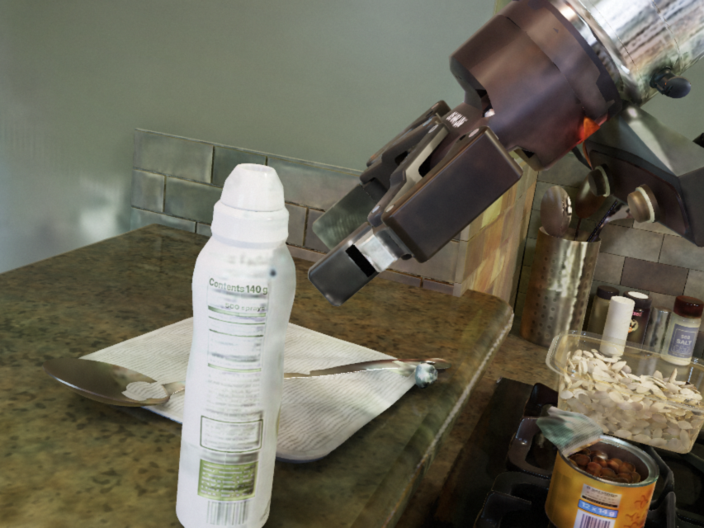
How far away does the metal utensil holder seen at column 553, row 299 sit from the point where this was shot, in mm?
1242 millimetres
Looking at this photo, what's the depth of the surface at column 344, row 170, in mm?
910 millimetres
The serving spoon seen at column 78, row 377 is how far from the camera, in mm?
561 millimetres
Distance between the white spray bottle seen at column 234, row 287 and the serving spoon seen at column 78, row 377 please
Answer in mm.
228 millimetres
Could you check if the white spray bottle seen at column 234, row 287 is closer to the camera than 300 millimetres? (Y/N)
N
